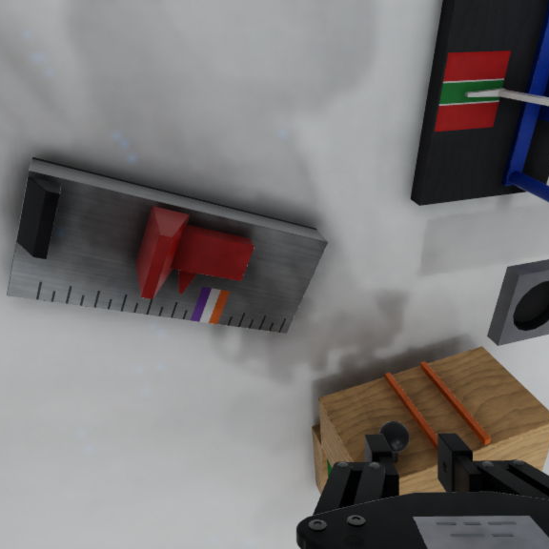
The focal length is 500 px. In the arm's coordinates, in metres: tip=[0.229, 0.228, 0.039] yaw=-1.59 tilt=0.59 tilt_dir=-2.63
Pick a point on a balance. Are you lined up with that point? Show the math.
Balance: at (489, 120)
Where the gripper would land: (330, 335)
Offset right in the image ~ 0.065 m
Offset up in the image ~ 0.105 m
Image right, in the arm's axes = (cos(yaw), sin(yaw)) = (cos(-1.59), sin(-1.59)) = (-0.019, -1.000)
Image up, in the arm's axes = (-sin(yaw), cos(yaw)) = (1.000, -0.019)
Move = offset right * image right + offset up * image up = 0.065 * (-0.019, -1.000) + 0.105 * (1.000, -0.019) = (0.104, -0.067) m
New position = tip + move = (0.229, 0.228) + (0.104, -0.067) = (0.333, 0.161) m
Length of the move = sqrt(0.104**2 + (-0.067)**2) = 0.124 m
Lined up (within 0.02 m)? 0.124 >= 0.02, so no
